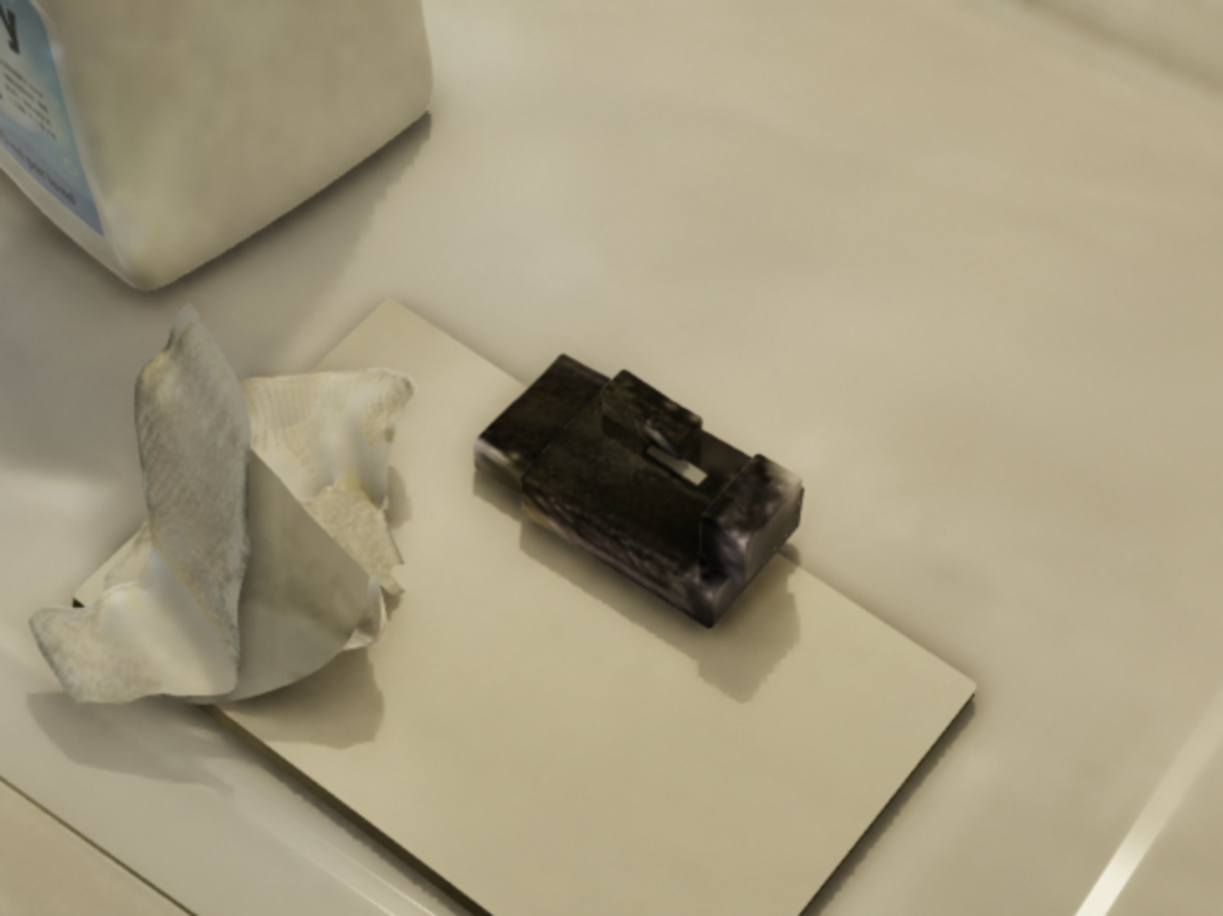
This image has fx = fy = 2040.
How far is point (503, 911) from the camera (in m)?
0.711
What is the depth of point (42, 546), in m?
0.796
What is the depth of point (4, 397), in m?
0.830
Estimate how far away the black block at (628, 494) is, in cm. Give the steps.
True span ~ 6.6 cm
Edges: (591, 556), (683, 407)
Apparent span = sqrt((683 - 591)**2 + (556 - 407)**2) = 175 px
Distance = focal length * true span / apparent span = 2040 * 6.6 / 175 = 76.9 cm
